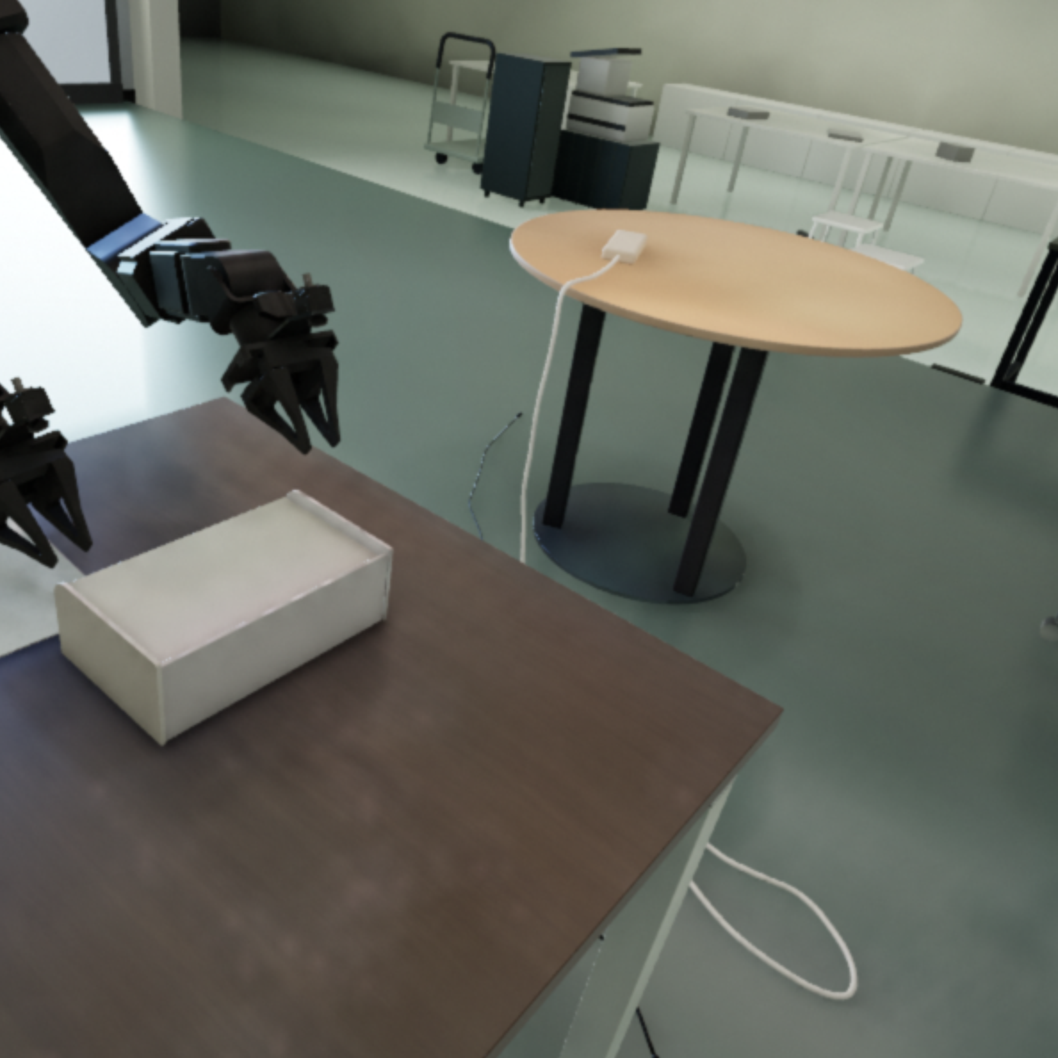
wondering how long the white drawer box is
Report lengths in cm. Answer in a sentence. Answer: I'd say 26.1cm.
Along the viewing direction, how far away is the white drawer box? Report lengths in cm. Tell me briefly. Answer: Maybe 75.9cm.
